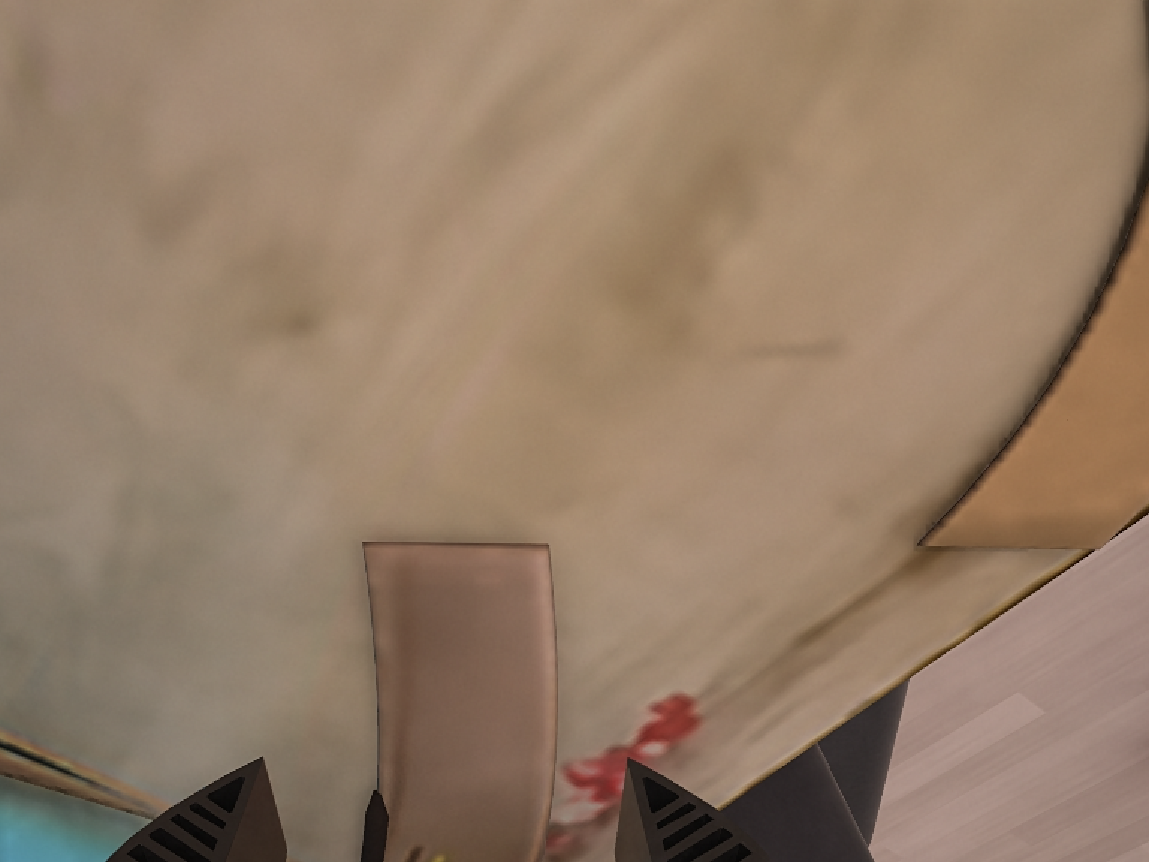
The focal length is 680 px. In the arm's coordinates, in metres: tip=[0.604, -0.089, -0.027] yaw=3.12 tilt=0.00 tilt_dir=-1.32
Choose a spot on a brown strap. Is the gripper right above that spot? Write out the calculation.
Brown strap: pixel (452, 669)
Where the gripper would land: (459, 628)
Gap right in the image ≈ -0.002 m
Gap up in the image ≈ -0.011 m
Image right, in the arm's axes = (cos(yaw), sin(yaw)) = (cos(3.12), sin(3.12)) = (-1.000, 0.022)
Image up, in the arm's axes = (-sin(yaw), cos(yaw)) = (-0.022, -1.000)
Move = gap right × image right + gap up × image up = -0.002 × (-1.000, 0.022) + (-0.011) × (-0.022, -1.000) = (0.002, 0.011) m
Target = tip + move = (0.604, -0.089) + (0.002, 0.011) = (0.606, -0.078) m
Length of the move = √(0.002² + 0.011²) = 0.011 m
Lined up (within 0.02 m)? 0.011 < 0.02, so yes
